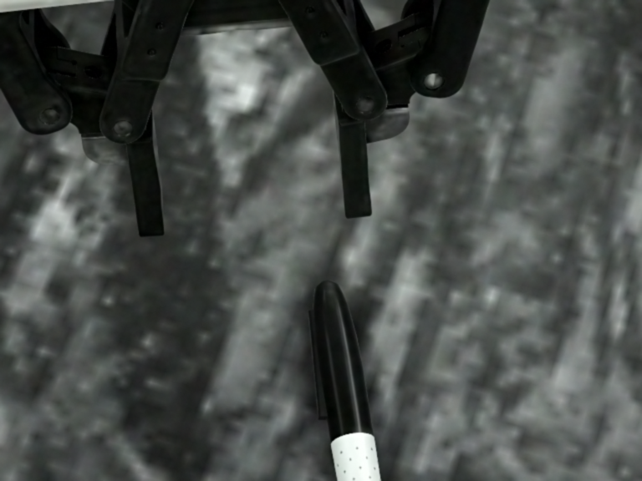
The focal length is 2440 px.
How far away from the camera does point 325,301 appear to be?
2.270 feet

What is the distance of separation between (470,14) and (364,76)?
0.03 metres

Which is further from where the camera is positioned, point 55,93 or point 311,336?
point 311,336

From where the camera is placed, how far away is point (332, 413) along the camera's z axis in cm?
67.7

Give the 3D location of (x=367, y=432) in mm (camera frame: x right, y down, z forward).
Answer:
(13, 53, 674)

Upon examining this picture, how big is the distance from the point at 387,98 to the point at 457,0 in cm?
4.1

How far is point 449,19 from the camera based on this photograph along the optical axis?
2.002ft

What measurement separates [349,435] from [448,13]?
5.08 inches

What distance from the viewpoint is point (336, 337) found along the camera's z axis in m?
0.69

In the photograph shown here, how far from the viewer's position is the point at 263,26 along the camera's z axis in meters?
0.61

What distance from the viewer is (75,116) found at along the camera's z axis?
632mm

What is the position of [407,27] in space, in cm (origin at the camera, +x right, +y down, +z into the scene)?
(2.2, -5.5, 63.4)

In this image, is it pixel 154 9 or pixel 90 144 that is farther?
pixel 90 144

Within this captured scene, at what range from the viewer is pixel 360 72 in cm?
62.0

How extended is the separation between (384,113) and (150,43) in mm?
71

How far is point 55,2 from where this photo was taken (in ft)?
1.61

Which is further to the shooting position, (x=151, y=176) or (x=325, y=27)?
(x=151, y=176)
